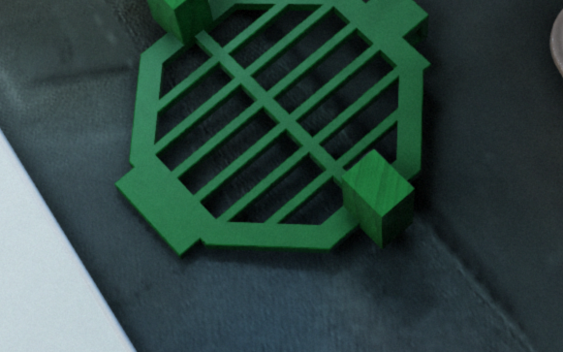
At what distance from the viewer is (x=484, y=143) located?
41.7 centimetres

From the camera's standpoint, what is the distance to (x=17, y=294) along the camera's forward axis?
1.273 ft

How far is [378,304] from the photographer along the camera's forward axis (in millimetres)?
394

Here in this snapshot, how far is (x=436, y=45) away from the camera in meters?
0.43

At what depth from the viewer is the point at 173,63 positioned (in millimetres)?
428

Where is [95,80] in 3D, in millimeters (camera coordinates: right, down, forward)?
(-56, -29, 424)

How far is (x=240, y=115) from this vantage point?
41.0 cm

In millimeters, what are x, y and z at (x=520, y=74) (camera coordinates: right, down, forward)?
(72, -31, 427)

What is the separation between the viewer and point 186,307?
0.39 metres

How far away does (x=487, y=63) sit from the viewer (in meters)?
0.43

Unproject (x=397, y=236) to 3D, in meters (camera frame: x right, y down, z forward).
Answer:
(0.032, 0.017, 0.397)

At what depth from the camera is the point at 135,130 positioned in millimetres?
410
